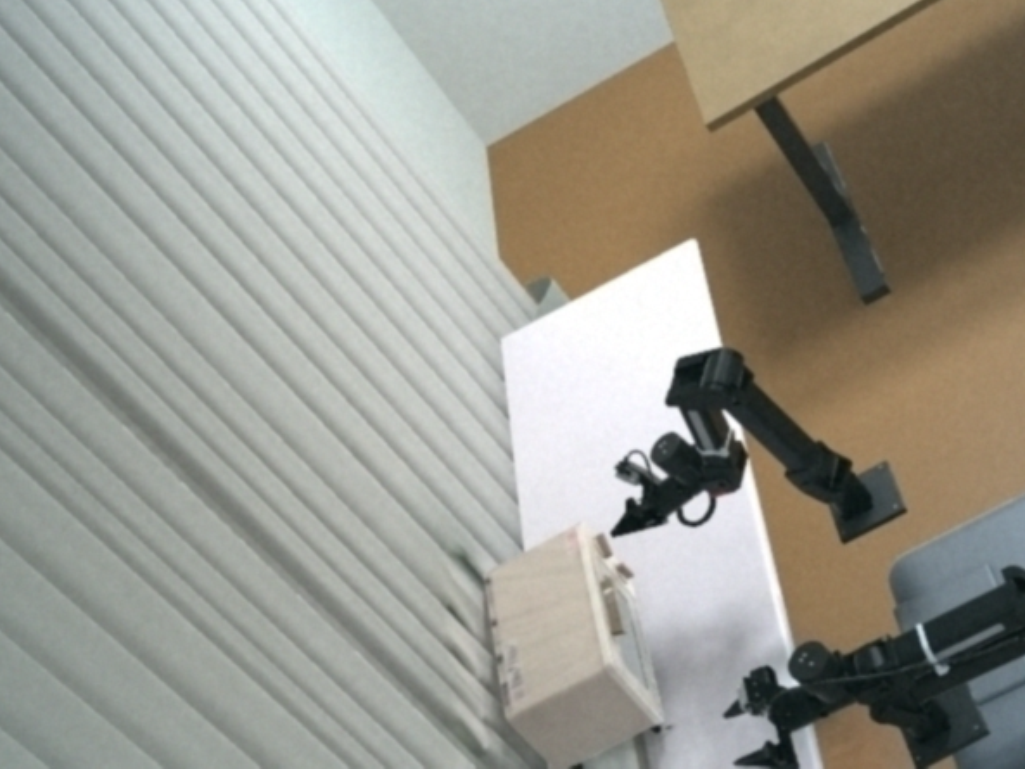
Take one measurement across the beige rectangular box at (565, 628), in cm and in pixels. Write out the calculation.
Physical size ≈ 39.6 cm
Opposite edges: (547, 539), (592, 756)
Size in the image = √((592 − 547)² + (756 − 539)²) = 222 px
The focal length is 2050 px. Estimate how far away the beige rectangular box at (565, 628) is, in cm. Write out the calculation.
Depth = focal length × physical size / size in the image = 2050 × 39.6 / 222 = 365.7 cm
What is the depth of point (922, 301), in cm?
491.7
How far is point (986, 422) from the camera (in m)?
4.55
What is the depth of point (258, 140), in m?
3.81
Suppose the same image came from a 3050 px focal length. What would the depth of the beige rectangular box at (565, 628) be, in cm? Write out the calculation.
Depth = focal length × physical size / size in the image = 3050 × 39.6 / 222 = 544.1 cm
